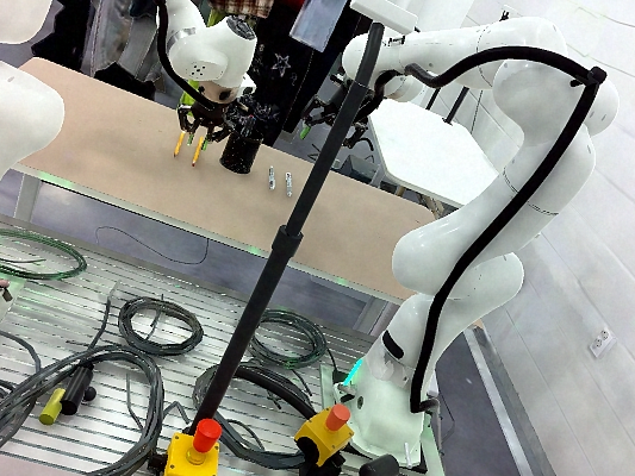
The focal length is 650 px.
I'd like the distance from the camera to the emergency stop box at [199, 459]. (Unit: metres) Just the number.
0.93

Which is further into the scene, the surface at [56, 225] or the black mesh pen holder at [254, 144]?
surface at [56, 225]

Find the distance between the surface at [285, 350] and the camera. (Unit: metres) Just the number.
1.34

